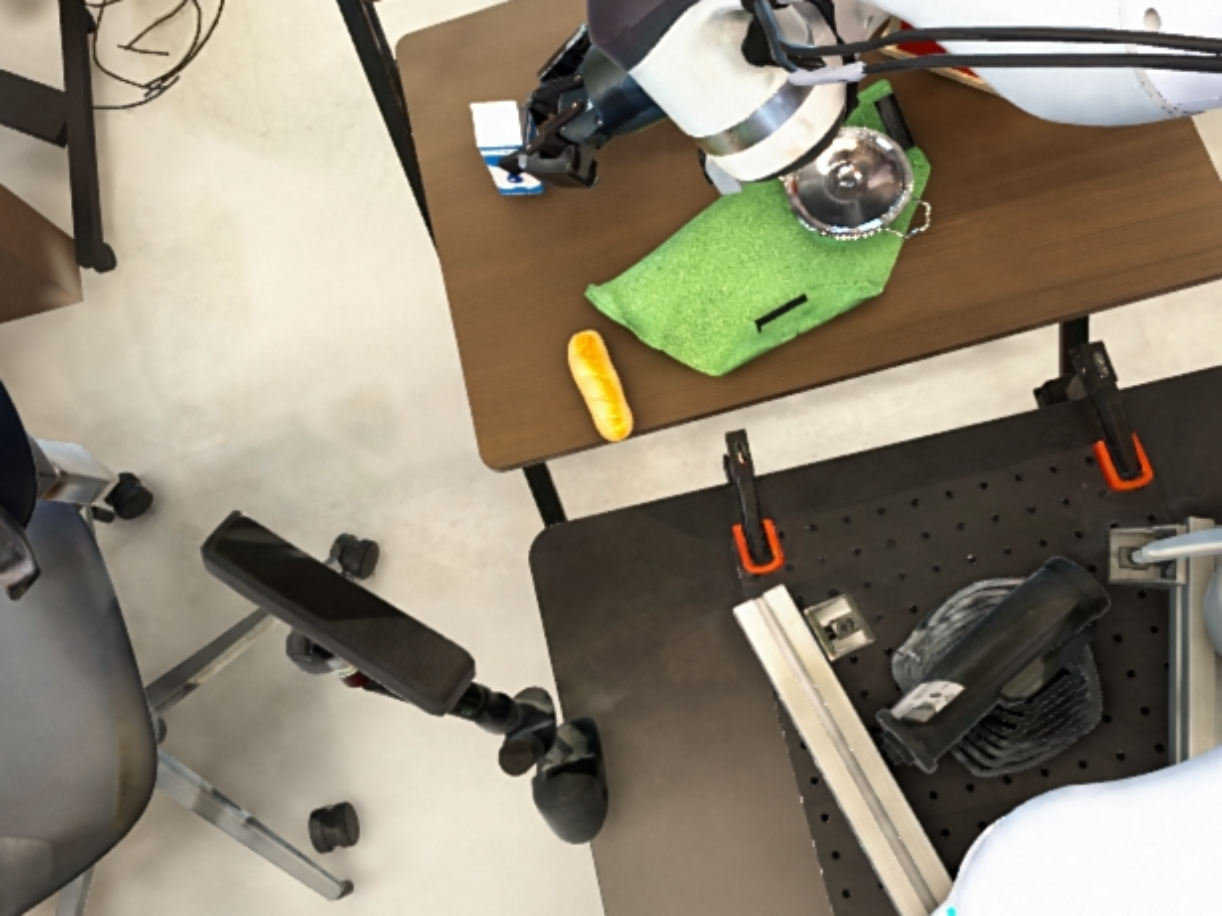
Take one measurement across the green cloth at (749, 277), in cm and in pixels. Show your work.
Real size: about 13.1 cm
Edge pixels: (711, 204), (782, 341)
Apparent size = sqrt((782 - 711)^2 + (341 - 204)^2) = 154 px
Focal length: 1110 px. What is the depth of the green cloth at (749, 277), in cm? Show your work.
Depth = focal length * real size / apparent size = 1110 * 13.1 / 154 = 94.4 cm
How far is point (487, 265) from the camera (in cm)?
99.0
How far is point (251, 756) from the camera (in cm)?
165.3
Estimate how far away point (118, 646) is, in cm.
118.4
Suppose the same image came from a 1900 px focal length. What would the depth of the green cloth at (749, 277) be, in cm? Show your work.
Depth = focal length * real size / apparent size = 1900 * 13.1 / 154 = 161.6 cm
